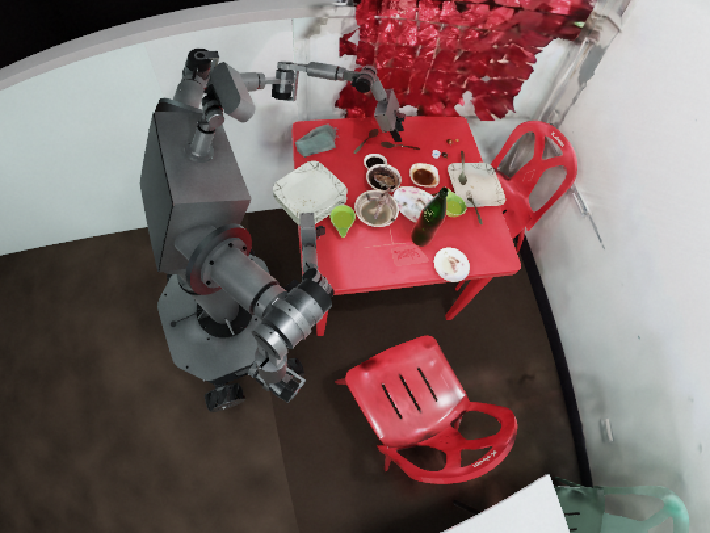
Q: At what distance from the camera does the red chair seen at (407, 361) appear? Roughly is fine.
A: 1.4 m
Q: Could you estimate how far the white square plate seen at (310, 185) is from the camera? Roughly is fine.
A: 1.3 m
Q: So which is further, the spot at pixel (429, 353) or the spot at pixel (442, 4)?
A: The spot at pixel (429, 353)
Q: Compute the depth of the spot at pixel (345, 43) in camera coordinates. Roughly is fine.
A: 1.2 m
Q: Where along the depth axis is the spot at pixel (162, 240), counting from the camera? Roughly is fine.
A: 0.7 m
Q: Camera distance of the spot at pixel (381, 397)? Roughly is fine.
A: 1.4 m
